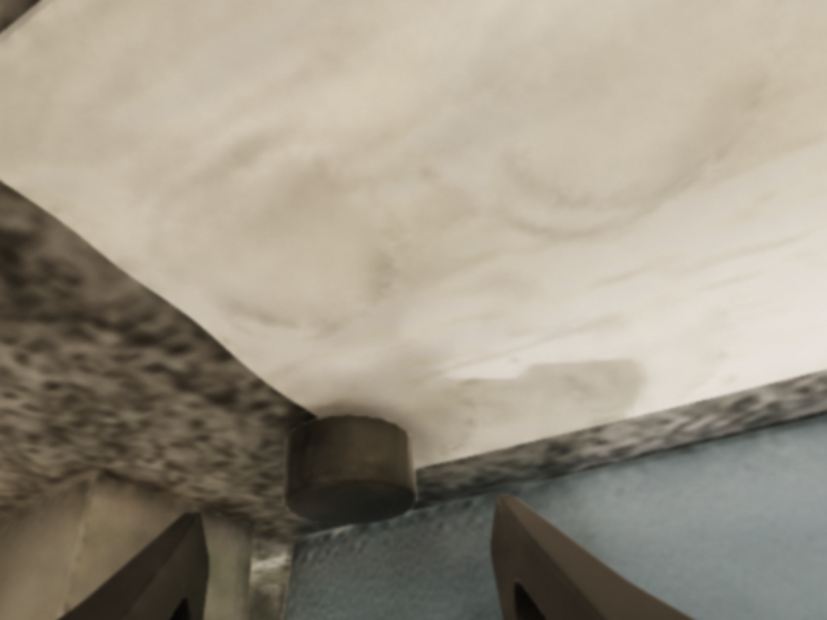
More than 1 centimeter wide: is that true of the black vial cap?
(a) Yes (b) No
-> a
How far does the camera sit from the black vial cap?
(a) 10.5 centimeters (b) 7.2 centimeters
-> a
